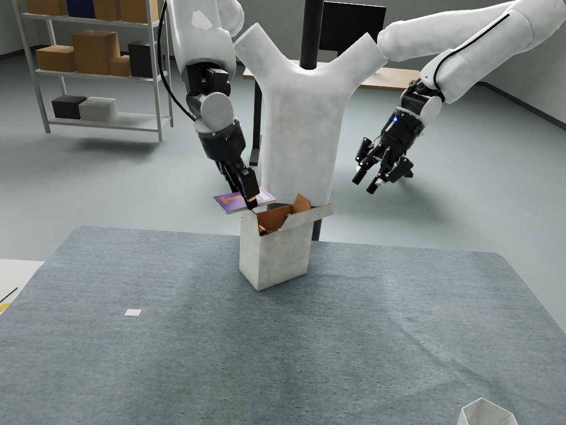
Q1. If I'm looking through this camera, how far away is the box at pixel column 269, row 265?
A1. around 824 mm

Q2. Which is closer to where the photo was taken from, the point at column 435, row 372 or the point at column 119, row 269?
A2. the point at column 435, row 372

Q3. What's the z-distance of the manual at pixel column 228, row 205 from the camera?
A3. around 740 mm

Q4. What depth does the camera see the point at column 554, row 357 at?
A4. around 752 mm

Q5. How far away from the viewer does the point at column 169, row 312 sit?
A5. around 775 mm

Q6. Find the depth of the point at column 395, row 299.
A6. around 859 mm

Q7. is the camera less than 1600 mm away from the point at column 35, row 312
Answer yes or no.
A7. yes

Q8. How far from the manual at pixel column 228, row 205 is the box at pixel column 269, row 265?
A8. around 172 mm

